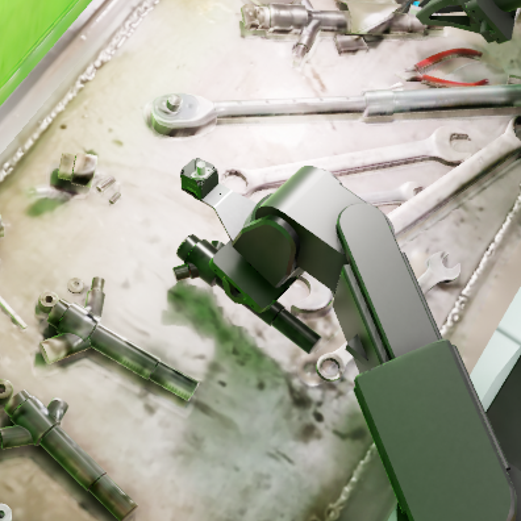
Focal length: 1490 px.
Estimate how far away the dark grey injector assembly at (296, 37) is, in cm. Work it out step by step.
Physical size ≈ 6.4 cm
Edges: (294, 4), (299, 61)
Apparent size = √((299 − 294)² + (61 − 4)²) = 57 px
Distance from the camera = focal length × physical size / apparent size = 1490 × 6.4 / 57 = 167.3 cm
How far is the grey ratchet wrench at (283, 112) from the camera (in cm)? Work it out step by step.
Physical size ≈ 40.2 cm
Edges: (150, 115), (515, 107)
Apparent size = √((515 − 150)² + (115 − 107)²) = 365 px
Distance from the camera = focal length × physical size / apparent size = 1490 × 40.2 / 365 = 164.1 cm
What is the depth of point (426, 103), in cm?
159.5
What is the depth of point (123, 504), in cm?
133.2
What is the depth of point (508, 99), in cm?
162.3
